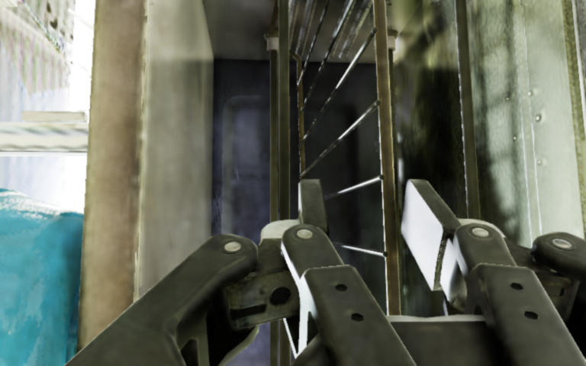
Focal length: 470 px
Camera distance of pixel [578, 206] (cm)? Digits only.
18.0
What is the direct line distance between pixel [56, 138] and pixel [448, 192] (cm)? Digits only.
55.1
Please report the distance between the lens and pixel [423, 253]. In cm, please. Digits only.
14.7
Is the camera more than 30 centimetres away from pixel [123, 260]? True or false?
False
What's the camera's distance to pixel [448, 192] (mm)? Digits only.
312
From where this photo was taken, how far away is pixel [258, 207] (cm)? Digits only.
44.3
